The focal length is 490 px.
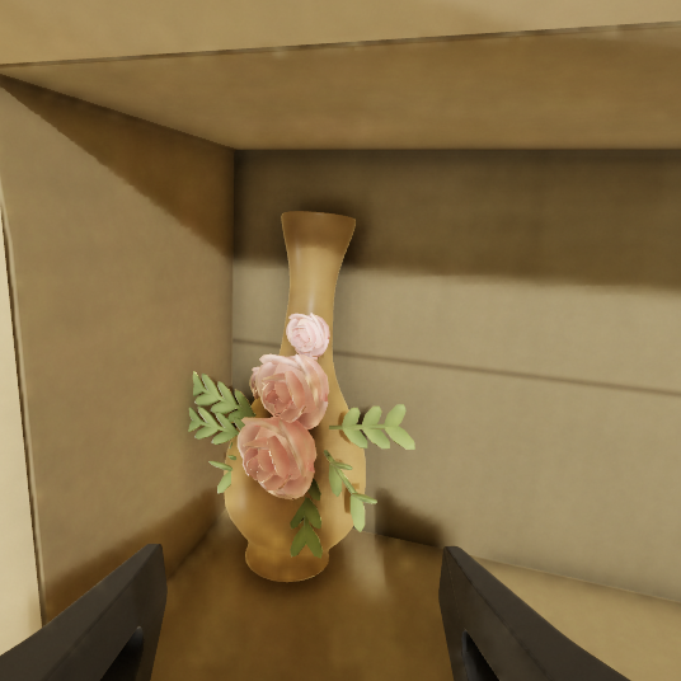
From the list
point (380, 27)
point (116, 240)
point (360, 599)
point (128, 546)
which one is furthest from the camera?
point (360, 599)

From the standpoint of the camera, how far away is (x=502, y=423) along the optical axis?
17.5 cm

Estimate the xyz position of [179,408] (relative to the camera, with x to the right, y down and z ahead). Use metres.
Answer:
(-0.052, 0.022, 0.156)

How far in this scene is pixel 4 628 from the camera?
10.0cm

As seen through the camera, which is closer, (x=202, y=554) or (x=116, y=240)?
(x=116, y=240)

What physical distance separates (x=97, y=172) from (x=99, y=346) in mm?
40

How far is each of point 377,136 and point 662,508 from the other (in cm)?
14.8

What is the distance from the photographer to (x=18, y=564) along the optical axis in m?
0.100

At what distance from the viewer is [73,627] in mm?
67

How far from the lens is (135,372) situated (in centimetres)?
13.0

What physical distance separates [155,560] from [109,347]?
52 millimetres

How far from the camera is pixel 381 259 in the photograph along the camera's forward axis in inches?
6.71

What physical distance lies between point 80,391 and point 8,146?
2.11 inches

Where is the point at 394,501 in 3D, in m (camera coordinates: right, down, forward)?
(0.020, 0.060, 0.190)

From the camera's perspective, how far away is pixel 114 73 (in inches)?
3.07

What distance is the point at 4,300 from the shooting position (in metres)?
0.087

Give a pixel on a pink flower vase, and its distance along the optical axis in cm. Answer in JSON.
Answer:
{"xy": [295, 408], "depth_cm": 14.0}

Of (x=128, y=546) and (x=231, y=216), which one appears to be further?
(x=231, y=216)
